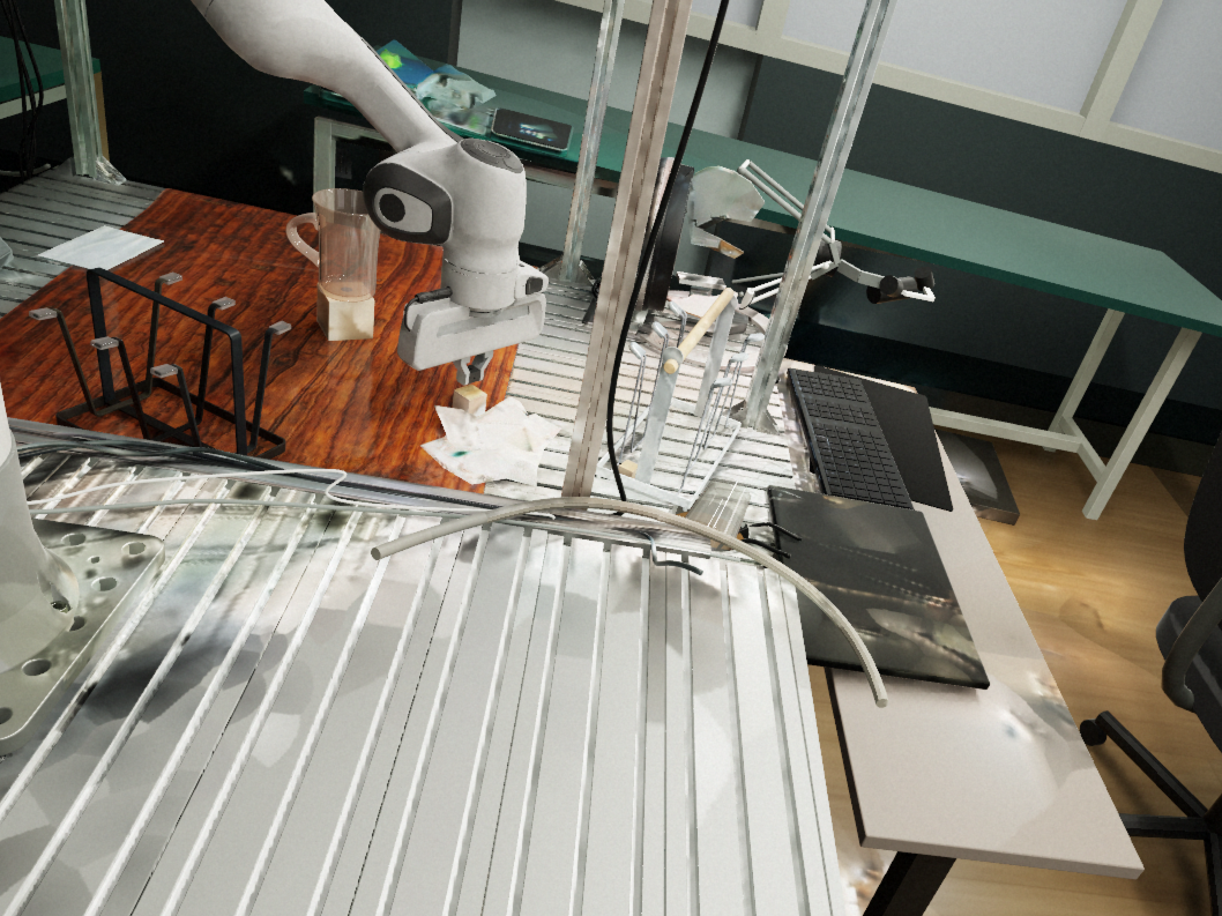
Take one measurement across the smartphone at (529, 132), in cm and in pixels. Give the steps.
Real span ~ 18.8 cm
Edges: (492, 123), (570, 142)
Span in pixels = sqrt((570 - 492)**2 + (142 - 123)**2) = 80 px
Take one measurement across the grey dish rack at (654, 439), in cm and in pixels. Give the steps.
Real span ~ 23.1 cm
Edges: (654, 496), (703, 315)
Span in pixels = sqrt((703 - 654)**2 + (496 - 315)**2) = 188 px
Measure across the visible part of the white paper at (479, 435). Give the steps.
Real span ~ 13.6 cm
Edges: (440, 418), (539, 461)
Span in pixels = sqrt((539 - 440)**2 + (461 - 418)**2) = 108 px
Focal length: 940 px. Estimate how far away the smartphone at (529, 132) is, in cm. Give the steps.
Depth = focal length * real span / span in pixels = 940 * 18.8 / 80 = 220.9 cm
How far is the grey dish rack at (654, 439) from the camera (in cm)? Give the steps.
Depth = focal length * real span / span in pixels = 940 * 23.1 / 188 = 115.5 cm
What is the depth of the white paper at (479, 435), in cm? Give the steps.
Depth = focal length * real span / span in pixels = 940 * 13.6 / 108 = 118.4 cm
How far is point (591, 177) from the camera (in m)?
1.557
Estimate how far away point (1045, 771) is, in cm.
95.7
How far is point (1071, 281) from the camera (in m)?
2.401
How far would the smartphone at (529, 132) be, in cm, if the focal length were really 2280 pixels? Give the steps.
Depth = focal length * real span / span in pixels = 2280 * 18.8 / 80 = 535.8 cm
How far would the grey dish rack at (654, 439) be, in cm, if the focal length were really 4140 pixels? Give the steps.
Depth = focal length * real span / span in pixels = 4140 * 23.1 / 188 = 508.7 cm
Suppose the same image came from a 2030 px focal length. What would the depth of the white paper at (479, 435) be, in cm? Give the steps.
Depth = focal length * real span / span in pixels = 2030 * 13.6 / 108 = 255.6 cm
